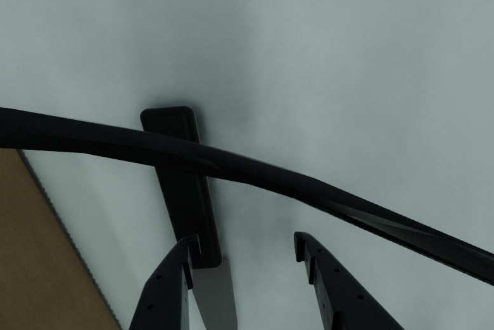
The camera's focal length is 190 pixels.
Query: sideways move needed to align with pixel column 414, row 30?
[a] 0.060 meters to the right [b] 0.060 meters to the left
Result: a
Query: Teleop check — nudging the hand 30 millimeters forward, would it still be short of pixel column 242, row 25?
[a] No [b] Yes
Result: a
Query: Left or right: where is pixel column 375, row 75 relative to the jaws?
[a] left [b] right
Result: b
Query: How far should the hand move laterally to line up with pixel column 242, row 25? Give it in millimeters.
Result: 10 millimeters to the left.
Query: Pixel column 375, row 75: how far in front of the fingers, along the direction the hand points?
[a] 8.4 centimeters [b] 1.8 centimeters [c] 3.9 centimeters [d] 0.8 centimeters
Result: b
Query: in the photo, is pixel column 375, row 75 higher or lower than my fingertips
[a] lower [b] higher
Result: b
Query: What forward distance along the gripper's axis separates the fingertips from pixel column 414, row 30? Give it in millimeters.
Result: 18 millimeters.
